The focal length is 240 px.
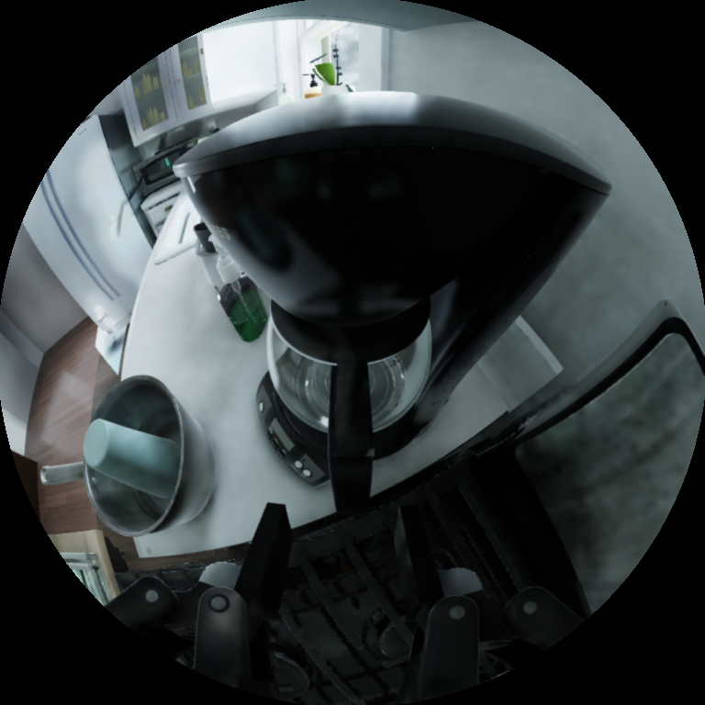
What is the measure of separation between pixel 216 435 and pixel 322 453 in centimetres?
16.4

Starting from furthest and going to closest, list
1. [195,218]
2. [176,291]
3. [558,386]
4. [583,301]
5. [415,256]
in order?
[195,218] > [176,291] > [558,386] > [583,301] > [415,256]

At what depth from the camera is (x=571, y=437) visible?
0.113m

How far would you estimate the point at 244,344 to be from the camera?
1.211 feet

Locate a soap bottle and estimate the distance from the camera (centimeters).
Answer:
(239, 302), 29.9 centimeters

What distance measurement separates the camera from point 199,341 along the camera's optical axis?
0.374 meters

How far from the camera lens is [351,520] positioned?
23.8 centimetres

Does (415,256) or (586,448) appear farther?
(586,448)

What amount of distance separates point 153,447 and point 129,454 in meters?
0.043

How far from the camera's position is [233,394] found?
322mm

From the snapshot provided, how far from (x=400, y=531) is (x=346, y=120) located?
113mm

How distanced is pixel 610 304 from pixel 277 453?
409 millimetres

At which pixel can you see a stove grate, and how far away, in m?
[474,490], 0.222 m

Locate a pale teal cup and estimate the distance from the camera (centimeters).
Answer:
[161, 463], 21.0 centimeters

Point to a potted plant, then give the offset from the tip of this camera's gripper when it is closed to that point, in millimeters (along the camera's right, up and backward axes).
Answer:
(330, 76), offset (-50, 752, -249)

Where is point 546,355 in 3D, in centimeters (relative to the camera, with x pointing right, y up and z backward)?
(24.4, -0.4, -24.0)

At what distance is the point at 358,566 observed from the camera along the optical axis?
181 millimetres

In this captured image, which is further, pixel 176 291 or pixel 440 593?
pixel 176 291

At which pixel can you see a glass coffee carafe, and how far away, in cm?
(298, 384), 15.9 cm

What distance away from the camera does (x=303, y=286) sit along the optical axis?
3.27 inches

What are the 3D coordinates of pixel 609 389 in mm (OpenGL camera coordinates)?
(151, -22, -85)

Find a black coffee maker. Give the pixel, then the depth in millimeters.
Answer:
(351, 217), 52 millimeters

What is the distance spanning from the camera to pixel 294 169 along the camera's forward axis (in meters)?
0.041
